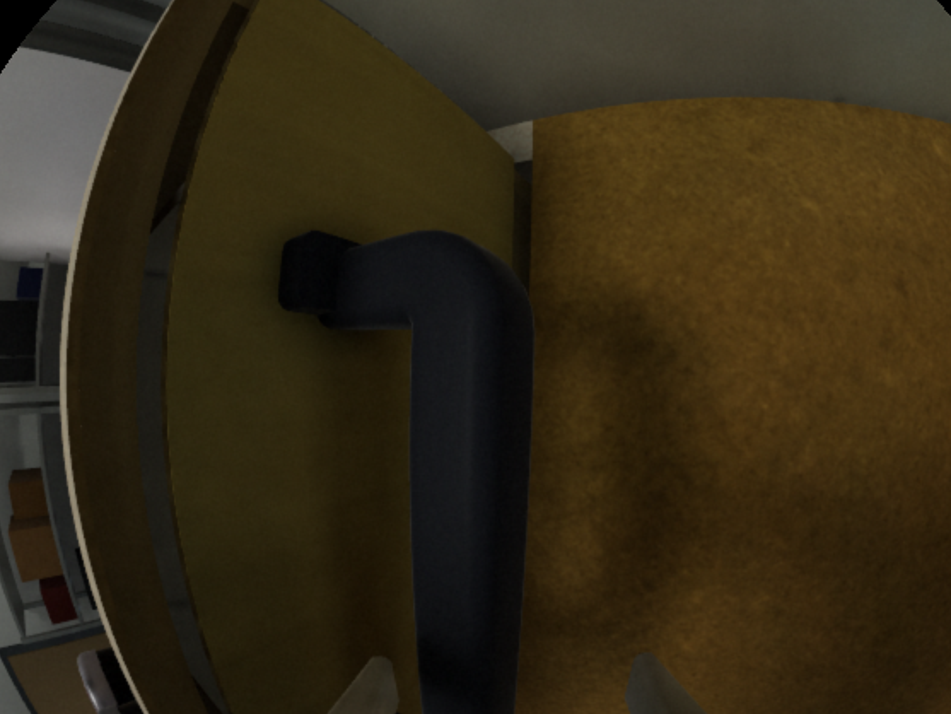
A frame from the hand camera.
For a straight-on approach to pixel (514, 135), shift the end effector 0.008 m right and 0.226 m up.
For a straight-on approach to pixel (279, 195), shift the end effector 0.065 m left and 0.126 m up.
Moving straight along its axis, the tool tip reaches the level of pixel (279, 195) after 0.024 m.
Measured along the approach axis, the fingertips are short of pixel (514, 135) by 0.170 m.
